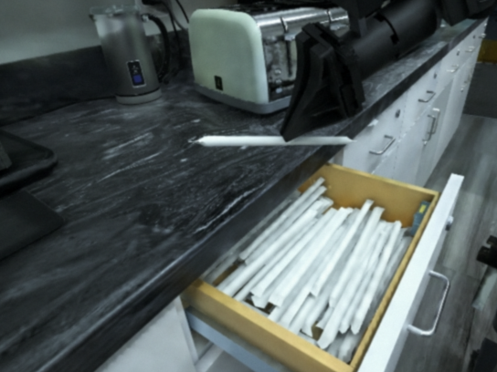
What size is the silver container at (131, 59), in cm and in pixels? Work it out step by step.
True size ≈ 14.4 cm
Opposite edges: (105, 57), (169, 36)
Size in the image = √((169 - 105)² + (57 - 36)²) = 67 px
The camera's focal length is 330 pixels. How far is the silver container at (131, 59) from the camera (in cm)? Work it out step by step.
Distance = focal length × true size / size in the image = 330 × 14.4 / 67 = 70.9 cm
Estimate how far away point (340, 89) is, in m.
0.371
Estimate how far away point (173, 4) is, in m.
0.911
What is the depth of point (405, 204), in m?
0.562
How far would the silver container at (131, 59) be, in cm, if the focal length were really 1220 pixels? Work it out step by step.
Distance = focal length × true size / size in the image = 1220 × 14.4 / 67 = 262.2 cm
